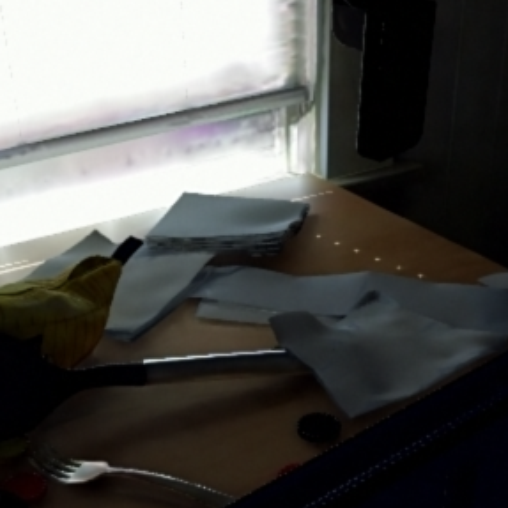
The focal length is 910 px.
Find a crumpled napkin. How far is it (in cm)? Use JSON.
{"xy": [409, 354], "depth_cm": 73.3}
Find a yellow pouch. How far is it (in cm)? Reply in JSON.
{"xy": [22, 308], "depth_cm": 67.9}
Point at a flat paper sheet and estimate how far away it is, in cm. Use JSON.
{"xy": [335, 300], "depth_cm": 83.6}
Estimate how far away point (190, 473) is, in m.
0.64
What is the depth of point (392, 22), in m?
0.22
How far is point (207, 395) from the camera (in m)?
0.73
